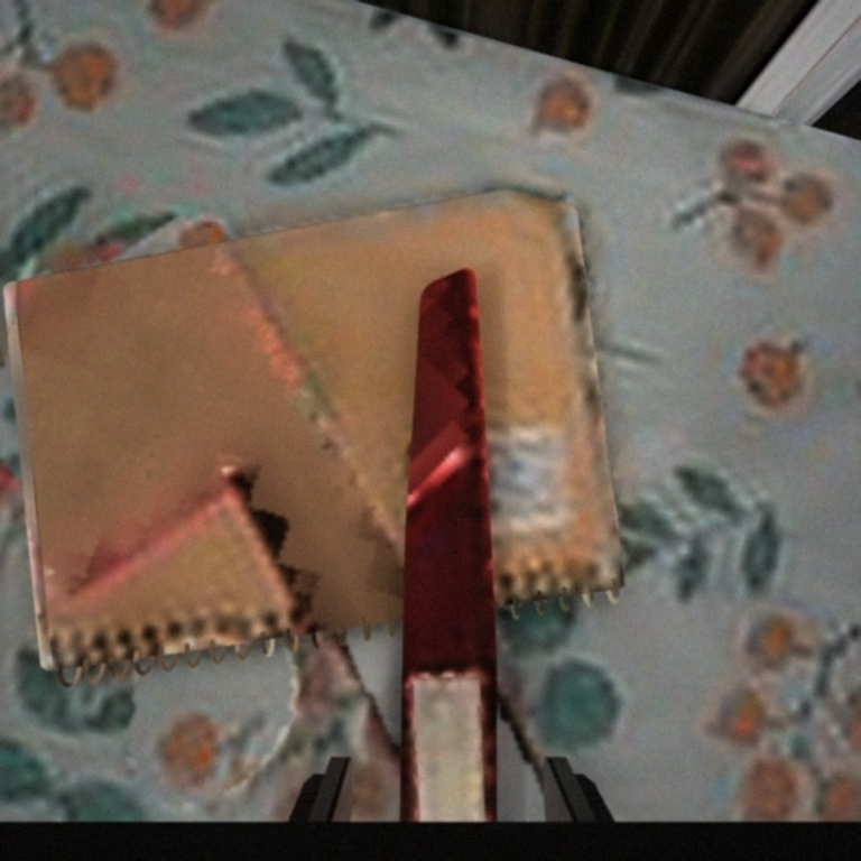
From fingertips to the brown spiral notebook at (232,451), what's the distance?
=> About 13.7 cm
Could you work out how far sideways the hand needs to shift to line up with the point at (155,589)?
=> Left 10.4 cm
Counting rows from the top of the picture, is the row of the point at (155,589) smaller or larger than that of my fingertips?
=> Smaller
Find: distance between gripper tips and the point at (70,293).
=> About 22.3 cm
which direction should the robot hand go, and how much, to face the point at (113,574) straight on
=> Left 12.0 cm / up 6.8 cm
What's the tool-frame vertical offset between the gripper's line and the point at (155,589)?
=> Up 6.3 cm
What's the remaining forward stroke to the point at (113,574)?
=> About 1.0 cm
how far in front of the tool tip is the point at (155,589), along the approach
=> About 0.9 cm
